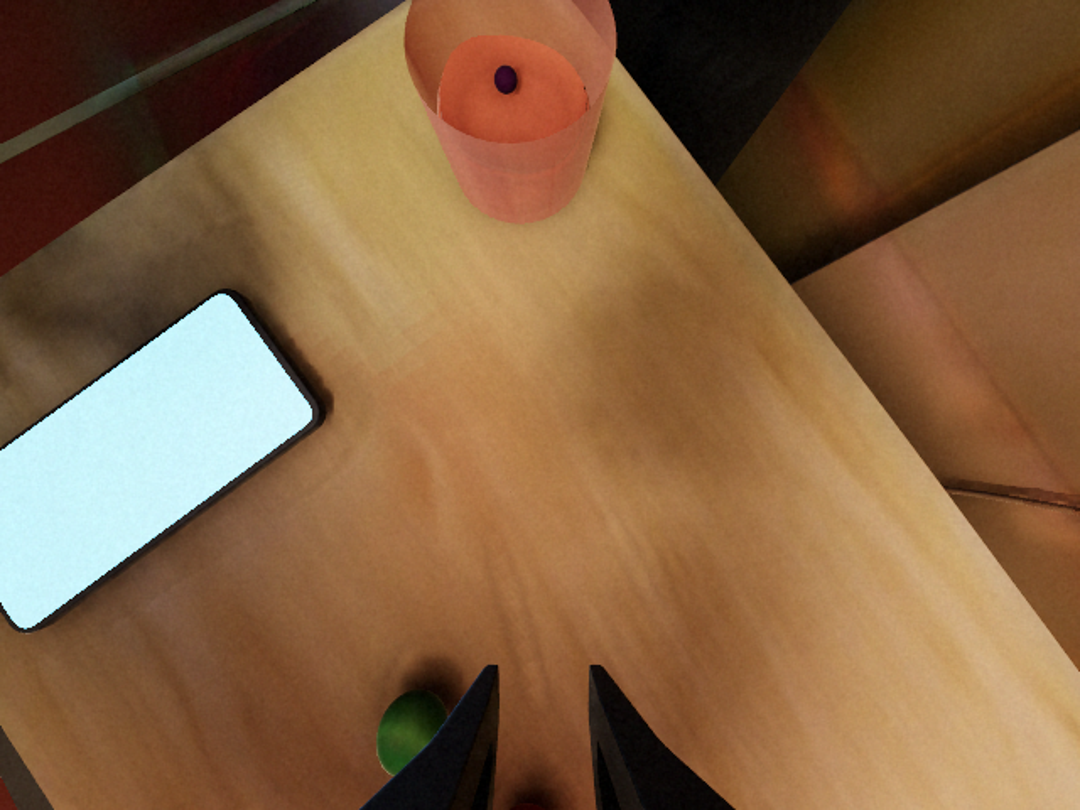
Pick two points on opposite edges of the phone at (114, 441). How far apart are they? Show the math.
Real size ≈ 7.4 cm
Opposite edges: (77, 391), (180, 530)
Size in pixels = √((180 - 77)² + (530 - 391)²) = 173 px
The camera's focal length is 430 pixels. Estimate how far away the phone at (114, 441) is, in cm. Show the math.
Distance = focal length · real size / size in pixels = 430 · 7.4 / 173 = 18.4 cm
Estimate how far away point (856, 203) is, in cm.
50.1
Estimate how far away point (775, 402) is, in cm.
19.4
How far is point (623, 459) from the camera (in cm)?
19.3
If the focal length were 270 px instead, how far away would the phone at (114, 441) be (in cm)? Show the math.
Distance = focal length · real size / size in pixels = 270 · 7.4 / 173 = 11.5 cm
